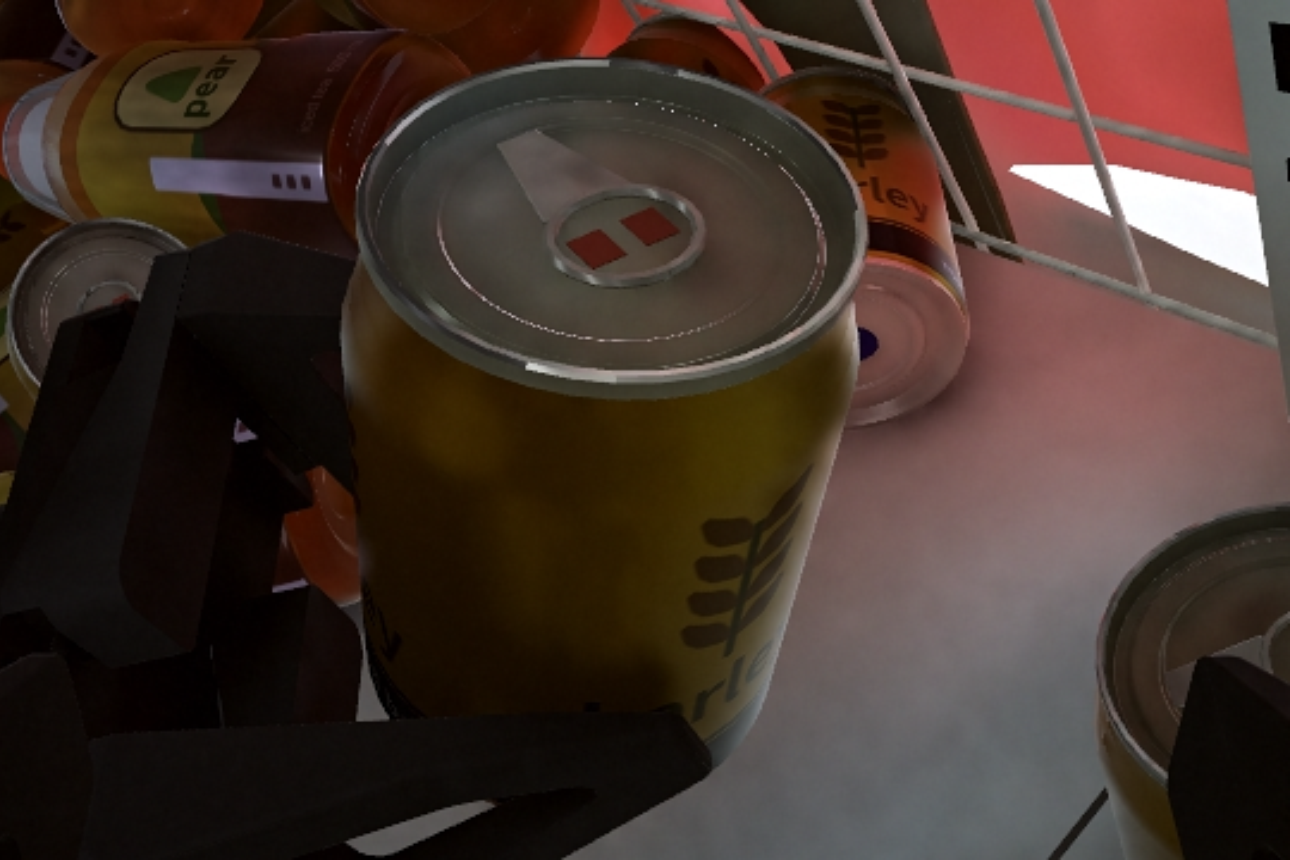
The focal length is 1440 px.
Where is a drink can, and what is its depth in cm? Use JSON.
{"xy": [660, 507], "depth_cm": 16.2}
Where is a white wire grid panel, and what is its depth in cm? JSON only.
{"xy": [901, 72], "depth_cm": 40.2}
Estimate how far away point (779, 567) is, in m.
0.19
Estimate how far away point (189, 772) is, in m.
0.18
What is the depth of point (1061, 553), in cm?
36.2
